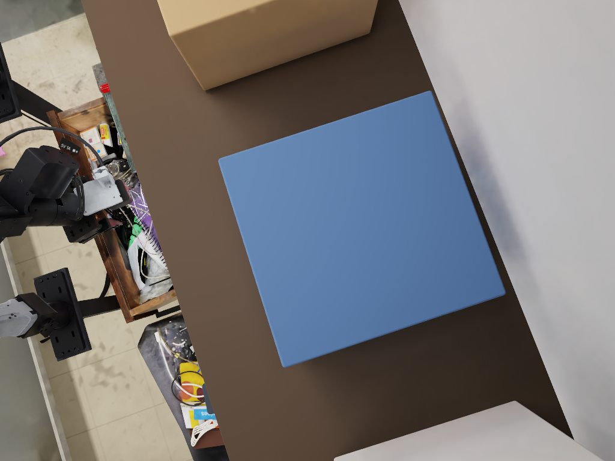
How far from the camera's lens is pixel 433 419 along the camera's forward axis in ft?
1.203

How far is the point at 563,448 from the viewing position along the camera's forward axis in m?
0.278

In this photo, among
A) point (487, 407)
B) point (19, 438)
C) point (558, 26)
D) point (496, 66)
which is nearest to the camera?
point (558, 26)

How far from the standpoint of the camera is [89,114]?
1.087 m

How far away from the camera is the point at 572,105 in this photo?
0.230 metres

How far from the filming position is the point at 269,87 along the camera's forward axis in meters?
0.396

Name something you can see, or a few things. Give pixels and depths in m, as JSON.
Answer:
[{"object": "blue carton", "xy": [319, 232], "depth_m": 0.303}]

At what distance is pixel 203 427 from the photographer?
1.001 metres

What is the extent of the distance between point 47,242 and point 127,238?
0.912 meters

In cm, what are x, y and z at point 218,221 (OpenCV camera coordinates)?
(-8.8, -0.9, 38.5)

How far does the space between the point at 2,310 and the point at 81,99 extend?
1427 mm

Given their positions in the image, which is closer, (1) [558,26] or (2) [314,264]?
(1) [558,26]

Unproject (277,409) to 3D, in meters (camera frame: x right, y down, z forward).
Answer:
(-0.029, 0.169, 0.369)

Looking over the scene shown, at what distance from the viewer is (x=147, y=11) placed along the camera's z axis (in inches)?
15.93

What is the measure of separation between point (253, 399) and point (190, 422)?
0.763 meters

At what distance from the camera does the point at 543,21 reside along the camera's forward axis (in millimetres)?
228

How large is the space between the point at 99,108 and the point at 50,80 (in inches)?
42.10

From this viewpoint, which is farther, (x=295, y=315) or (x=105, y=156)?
(x=105, y=156)
